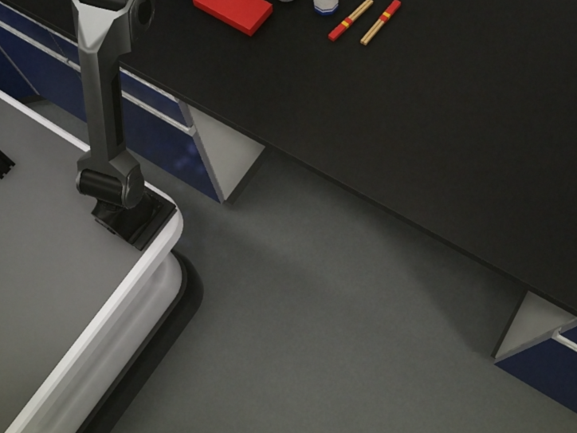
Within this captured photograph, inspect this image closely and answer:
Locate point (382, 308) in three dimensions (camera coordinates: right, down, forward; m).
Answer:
(0.293, 0.285, 1.738)

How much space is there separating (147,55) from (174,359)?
37.25 inches

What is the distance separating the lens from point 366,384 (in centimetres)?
165.7

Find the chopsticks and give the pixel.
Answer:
[337, 29]

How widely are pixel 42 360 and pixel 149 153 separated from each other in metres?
0.95

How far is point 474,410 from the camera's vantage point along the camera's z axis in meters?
1.61

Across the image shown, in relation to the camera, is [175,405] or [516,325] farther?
[175,405]

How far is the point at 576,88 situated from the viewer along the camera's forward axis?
109.0 centimetres

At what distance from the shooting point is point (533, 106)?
1.08 meters

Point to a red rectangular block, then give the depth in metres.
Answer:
[241,13], 1.177 metres

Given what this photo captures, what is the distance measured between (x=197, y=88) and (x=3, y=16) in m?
0.71

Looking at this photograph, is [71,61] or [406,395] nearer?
[71,61]

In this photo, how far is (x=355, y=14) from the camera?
3.866ft

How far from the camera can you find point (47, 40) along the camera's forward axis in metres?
1.43

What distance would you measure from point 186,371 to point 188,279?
31.0 cm

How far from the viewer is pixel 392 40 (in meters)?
1.16

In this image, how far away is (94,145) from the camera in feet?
2.81

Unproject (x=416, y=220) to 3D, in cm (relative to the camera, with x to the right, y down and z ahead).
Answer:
(23.0, 0.7, 100.6)

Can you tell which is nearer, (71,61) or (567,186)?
(567,186)
